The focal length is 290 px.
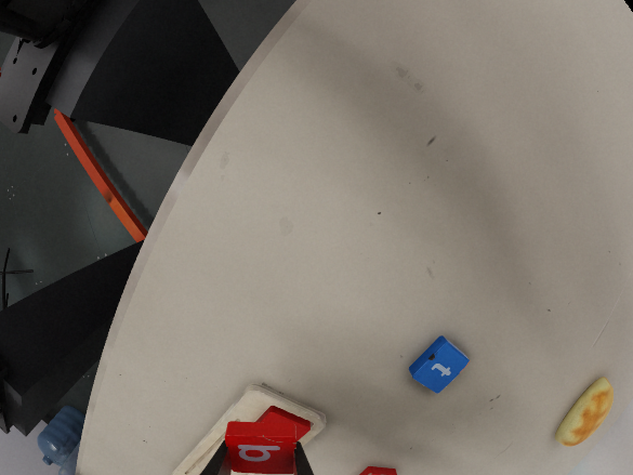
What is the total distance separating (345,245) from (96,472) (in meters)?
0.39

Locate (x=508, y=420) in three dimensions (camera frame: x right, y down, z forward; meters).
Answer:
(0.191, 0.170, 0.198)

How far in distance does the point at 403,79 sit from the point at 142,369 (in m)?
0.24

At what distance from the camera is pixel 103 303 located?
0.46 m

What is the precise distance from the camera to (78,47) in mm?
129

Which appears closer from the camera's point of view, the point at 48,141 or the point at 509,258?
the point at 509,258

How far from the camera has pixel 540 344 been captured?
7.09 inches

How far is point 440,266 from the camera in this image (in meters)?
0.16

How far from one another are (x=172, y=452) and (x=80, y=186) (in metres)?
1.12

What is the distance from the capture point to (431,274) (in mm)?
159

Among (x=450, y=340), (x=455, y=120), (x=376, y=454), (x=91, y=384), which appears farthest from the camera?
(x=91, y=384)

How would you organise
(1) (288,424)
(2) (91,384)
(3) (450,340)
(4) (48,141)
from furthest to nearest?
1. (2) (91,384)
2. (4) (48,141)
3. (3) (450,340)
4. (1) (288,424)

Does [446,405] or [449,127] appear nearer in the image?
[449,127]

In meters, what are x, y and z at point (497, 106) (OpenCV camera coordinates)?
(0.112, -0.079, 0.141)

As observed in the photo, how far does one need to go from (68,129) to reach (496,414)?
4.198 ft

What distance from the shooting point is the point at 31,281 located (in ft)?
2.98

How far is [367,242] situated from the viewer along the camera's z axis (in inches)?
6.00

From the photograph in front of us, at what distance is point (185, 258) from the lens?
5.80 inches

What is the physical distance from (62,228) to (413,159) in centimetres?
133.0

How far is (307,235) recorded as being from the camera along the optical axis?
0.15 metres

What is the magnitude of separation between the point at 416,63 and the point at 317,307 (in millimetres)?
148

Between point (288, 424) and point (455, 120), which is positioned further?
point (455, 120)

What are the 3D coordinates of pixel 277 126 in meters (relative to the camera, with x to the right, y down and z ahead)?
(-0.019, -0.056, 0.137)
